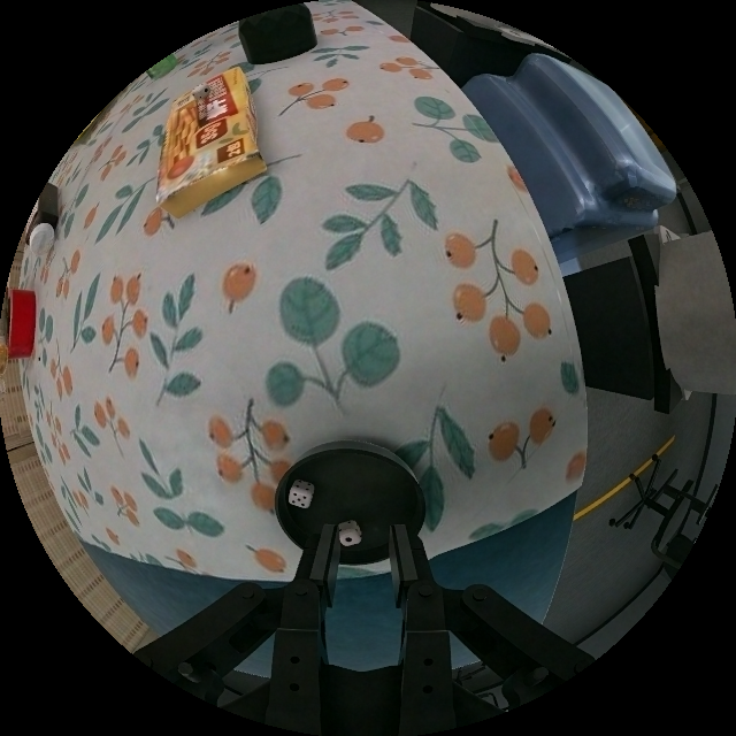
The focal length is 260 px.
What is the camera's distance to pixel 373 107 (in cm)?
11.5

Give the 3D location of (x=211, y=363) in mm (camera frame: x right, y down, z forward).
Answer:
(-91, -2, 129)

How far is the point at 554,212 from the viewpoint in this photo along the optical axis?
20.3 cm

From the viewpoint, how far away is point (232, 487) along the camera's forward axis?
0.14 m

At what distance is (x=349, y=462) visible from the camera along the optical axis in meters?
0.13

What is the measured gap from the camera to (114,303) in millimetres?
124

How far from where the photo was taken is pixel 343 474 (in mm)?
132

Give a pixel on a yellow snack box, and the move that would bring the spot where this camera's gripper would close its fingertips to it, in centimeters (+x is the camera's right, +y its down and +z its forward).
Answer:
(216,146), offset (-9.1, -22.0, -0.6)

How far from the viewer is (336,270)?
12.6 cm

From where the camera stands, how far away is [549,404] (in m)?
0.13

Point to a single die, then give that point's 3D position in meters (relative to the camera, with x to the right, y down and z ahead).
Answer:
[297,492], at (-0.037, 0.066, 0.120)

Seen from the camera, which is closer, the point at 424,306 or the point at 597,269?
the point at 424,306

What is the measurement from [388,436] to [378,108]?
0.22 meters

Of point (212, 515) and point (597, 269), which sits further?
point (597, 269)

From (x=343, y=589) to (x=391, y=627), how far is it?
8.5cm

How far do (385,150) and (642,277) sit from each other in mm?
245

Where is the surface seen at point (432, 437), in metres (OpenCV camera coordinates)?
(0.036, 0.038, 0.134)

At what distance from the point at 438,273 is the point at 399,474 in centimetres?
11.1

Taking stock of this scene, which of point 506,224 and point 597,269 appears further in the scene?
point 597,269
